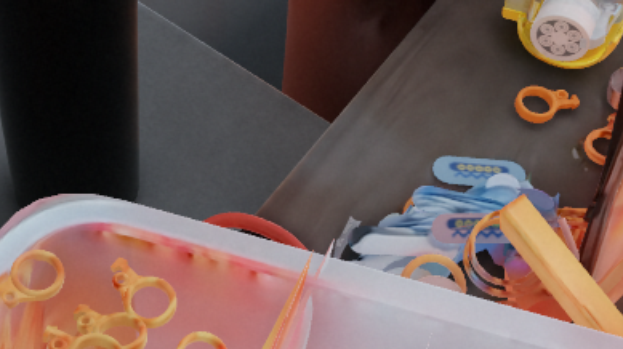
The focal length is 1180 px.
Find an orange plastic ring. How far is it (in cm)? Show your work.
Pixel: (559, 98)
Opposite edges: (516, 104), (579, 104)
Size in pixels = 579 − 516 = 63 px
Real size ≈ 3.8 cm
Distance from the camera = focal length × real size ÷ size in pixels = 1180 × 3.8 ÷ 63 = 71.2 cm
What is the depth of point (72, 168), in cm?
108.0
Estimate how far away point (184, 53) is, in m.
1.298
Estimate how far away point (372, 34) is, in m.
1.263
